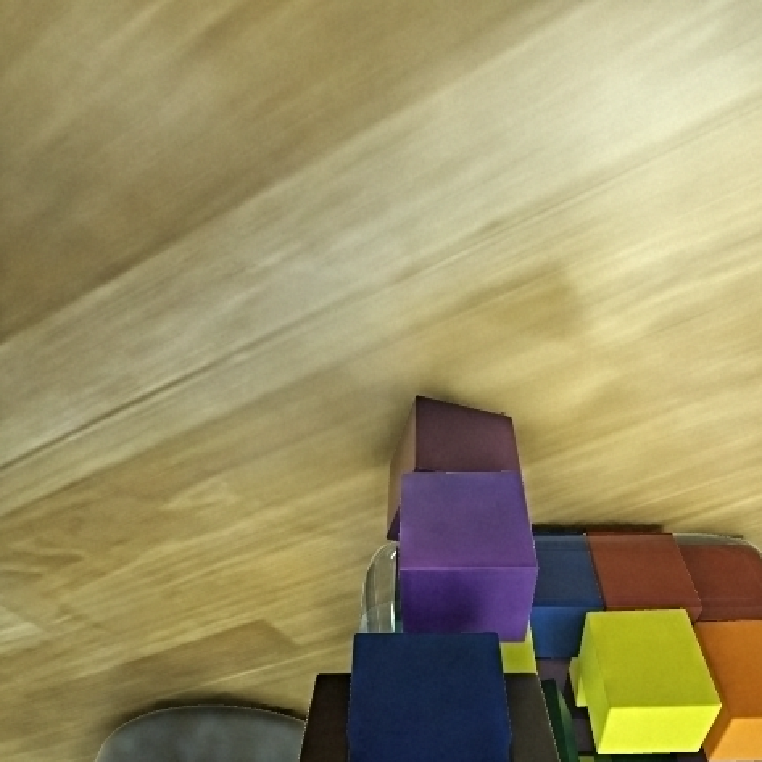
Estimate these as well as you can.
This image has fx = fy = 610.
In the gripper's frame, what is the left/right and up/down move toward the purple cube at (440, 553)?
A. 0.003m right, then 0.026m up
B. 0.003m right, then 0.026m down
A.
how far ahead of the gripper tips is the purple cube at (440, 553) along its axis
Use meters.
0.015m
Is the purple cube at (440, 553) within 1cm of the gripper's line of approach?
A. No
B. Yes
A.
